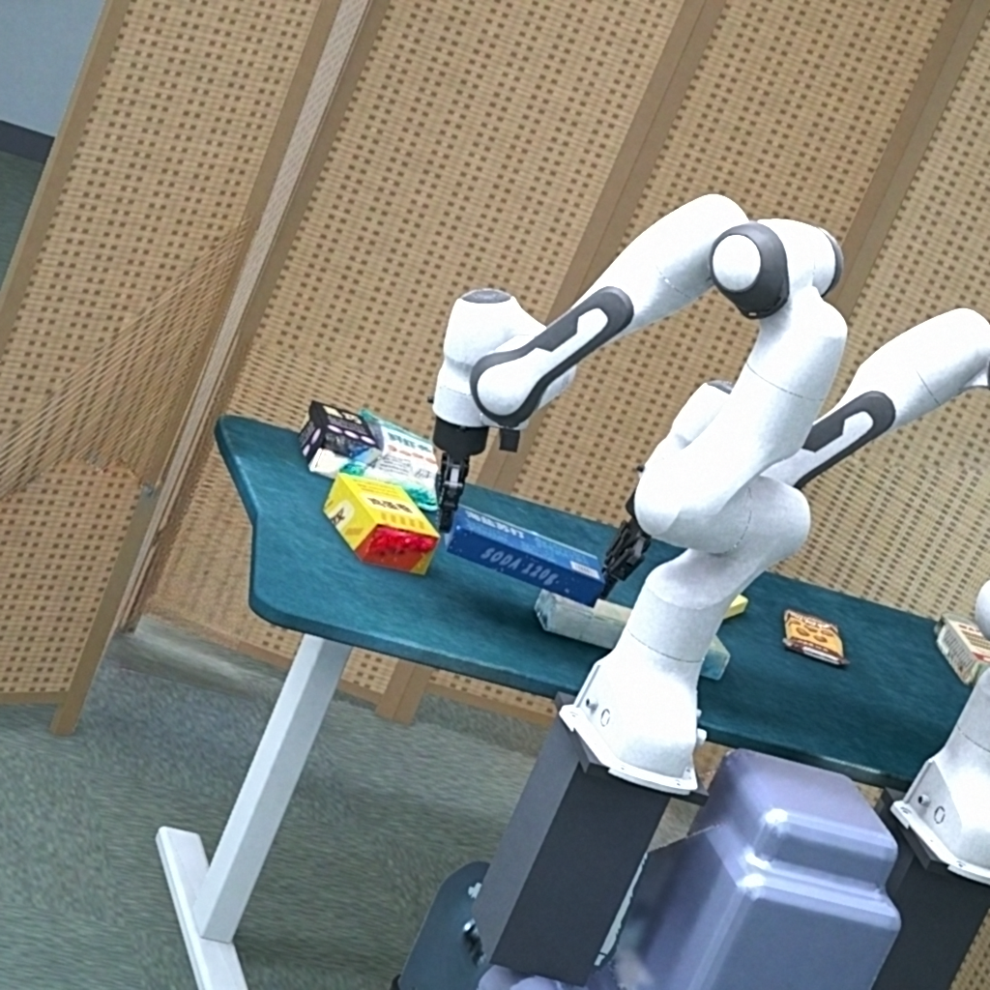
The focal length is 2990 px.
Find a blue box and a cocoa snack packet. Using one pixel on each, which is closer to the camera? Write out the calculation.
Blue box: at (500, 551), depth: about 411.1 cm
Cocoa snack packet: at (798, 628), depth: about 460.3 cm
Comparison: 411.1 < 460.3
Closer to the camera: blue box
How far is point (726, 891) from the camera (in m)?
3.858
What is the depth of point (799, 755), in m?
4.191
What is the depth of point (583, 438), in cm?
540.9
